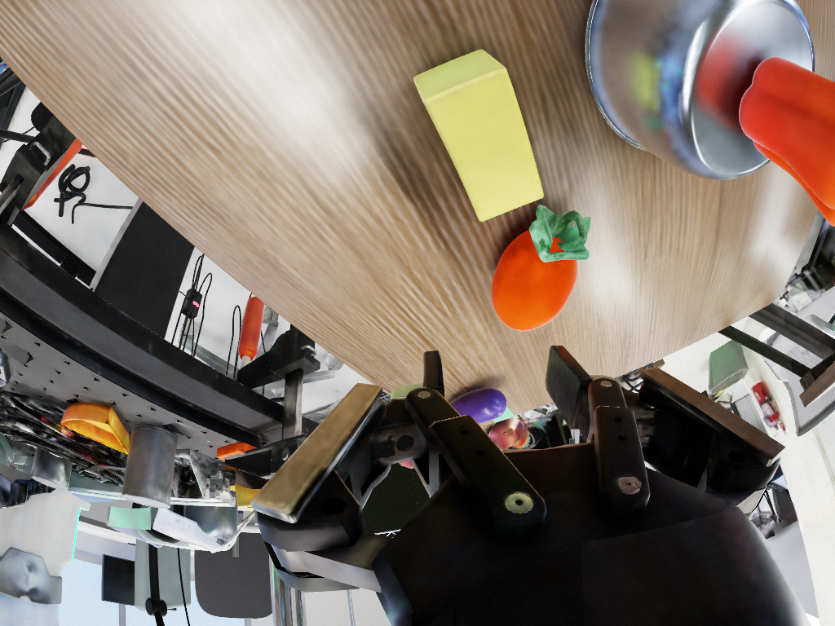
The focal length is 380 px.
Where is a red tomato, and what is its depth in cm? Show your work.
Location: (527, 306)
Edge pixels: (504, 250), (574, 284)
Apparent size = sqrt((574 - 504)**2 + (284 - 250)**2) = 78 px
Physical size ~ 3.9 cm
Distance = focal length * physical size / apparent size = 380 * 3.9 / 78 = 19.0 cm
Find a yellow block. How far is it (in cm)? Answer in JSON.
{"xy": [467, 112], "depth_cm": 11.3}
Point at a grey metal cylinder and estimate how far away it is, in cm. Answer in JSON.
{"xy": [143, 487], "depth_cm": 21.7}
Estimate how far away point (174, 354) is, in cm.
21.8
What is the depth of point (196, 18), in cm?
9.2
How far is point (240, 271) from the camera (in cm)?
19.3
